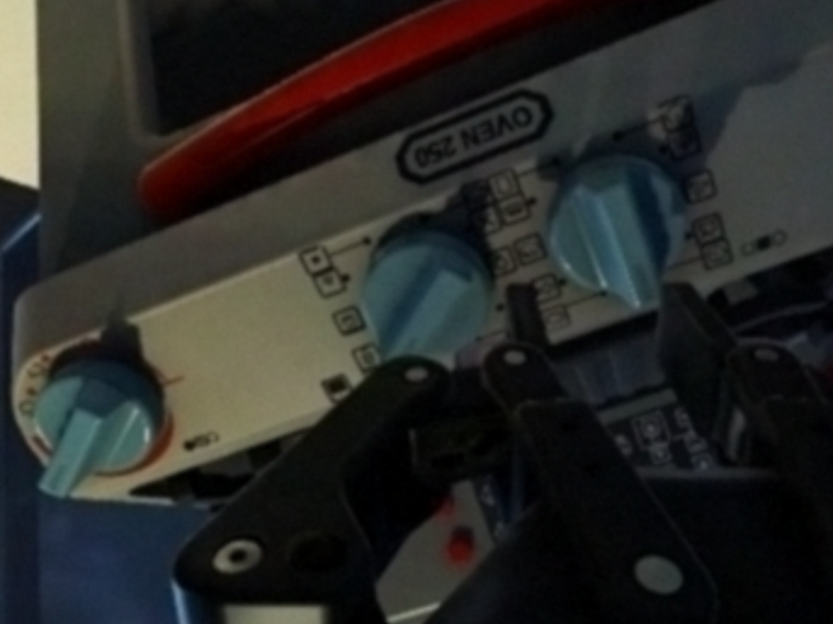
To get my fingers lined up with the point at [392, 86], which way and how far do I move sideways? Reply in plain English.
Something like 5.7 centimeters to the left.
Does the TCP fall short of the point at [392, 86] after 4 centimeters along its heading?
yes
